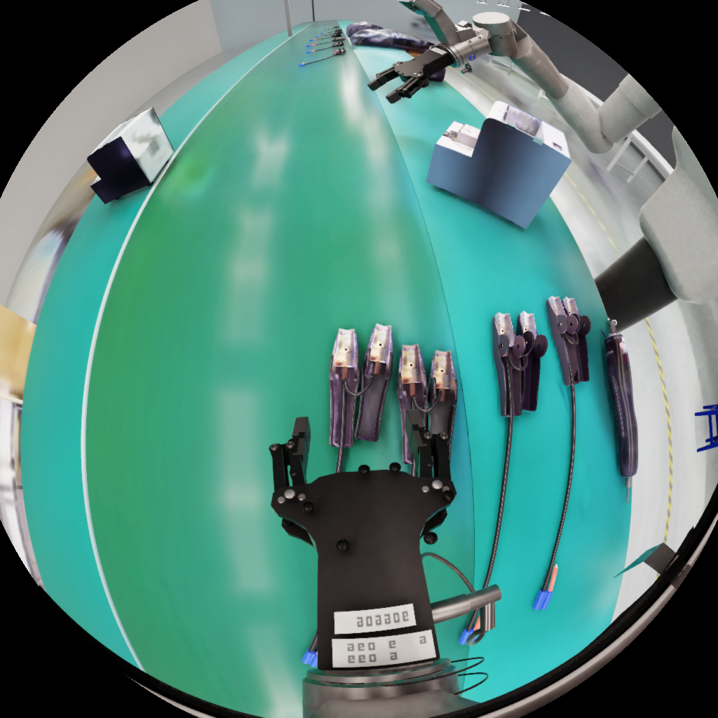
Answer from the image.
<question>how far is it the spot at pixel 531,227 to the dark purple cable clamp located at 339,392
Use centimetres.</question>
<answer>39.9 cm</answer>
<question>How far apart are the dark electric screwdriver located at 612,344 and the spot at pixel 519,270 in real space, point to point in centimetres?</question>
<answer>17.5 cm</answer>
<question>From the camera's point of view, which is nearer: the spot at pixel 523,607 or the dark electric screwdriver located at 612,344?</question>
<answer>the spot at pixel 523,607</answer>
